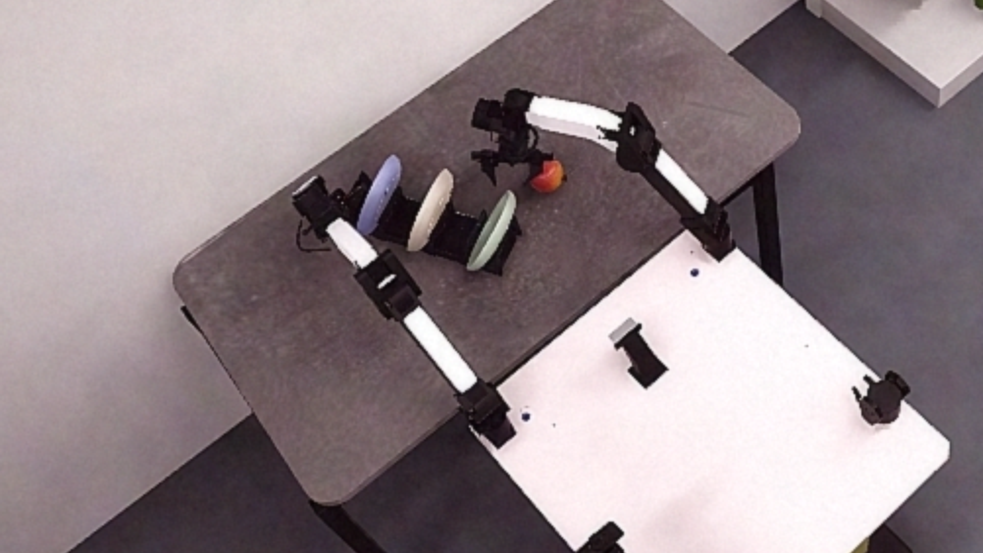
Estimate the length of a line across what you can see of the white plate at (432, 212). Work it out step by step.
True size ≈ 18.8 cm
Edge pixels: (411, 250), (450, 172)
Apparent size = √((450 − 411)² + (250 − 172)²) = 87 px
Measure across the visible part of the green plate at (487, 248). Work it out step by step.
True size ≈ 18.0 cm
Edge pixels: (474, 270), (512, 194)
Apparent size = √((512 − 474)² + (270 − 194)²) = 85 px
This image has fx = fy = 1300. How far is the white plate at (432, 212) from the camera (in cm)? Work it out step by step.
Distance = focal length × true size ÷ apparent size = 1300 × 18.8 ÷ 87 = 280.9 cm
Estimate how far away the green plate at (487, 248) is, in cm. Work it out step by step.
Distance = focal length × true size ÷ apparent size = 1300 × 18.0 ÷ 85 = 275.3 cm
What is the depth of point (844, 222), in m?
3.675
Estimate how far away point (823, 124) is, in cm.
386.9
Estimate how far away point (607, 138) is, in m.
2.532
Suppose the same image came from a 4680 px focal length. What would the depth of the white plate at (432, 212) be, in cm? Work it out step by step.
Distance = focal length × true size ÷ apparent size = 4680 × 18.8 ÷ 87 = 1011.3 cm
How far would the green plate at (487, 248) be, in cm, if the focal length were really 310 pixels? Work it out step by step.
Distance = focal length × true size ÷ apparent size = 310 × 18.0 ÷ 85 = 65.6 cm
